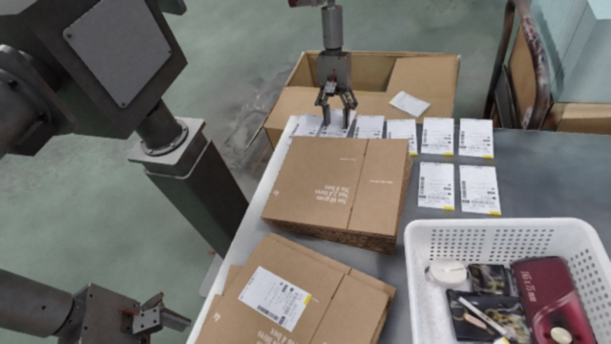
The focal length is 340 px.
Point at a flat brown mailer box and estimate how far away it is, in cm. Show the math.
Pixel: (335, 187)
Edge pixels: (278, 171), (401, 188)
Apparent size = sqrt((401 - 278)^2 + (188 - 171)^2) = 124 px
Physical size ≈ 29.8 cm
Depth = focal length * physical size / apparent size = 340 * 29.8 / 124 = 81.7 cm
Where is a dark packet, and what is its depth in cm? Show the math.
Pixel: (492, 286)
Edge pixels: (450, 315), (519, 299)
Apparent size = sqrt((519 - 450)^2 + (315 - 299)^2) = 71 px
Physical size ≈ 12.4 cm
Depth = focal length * physical size / apparent size = 340 * 12.4 / 71 = 59.4 cm
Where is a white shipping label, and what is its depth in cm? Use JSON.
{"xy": [480, 180], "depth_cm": 78.7}
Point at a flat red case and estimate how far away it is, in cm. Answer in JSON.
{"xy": [550, 322], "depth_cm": 55.7}
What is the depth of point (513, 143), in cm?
83.7
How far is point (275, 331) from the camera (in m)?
0.63
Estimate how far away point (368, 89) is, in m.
1.67
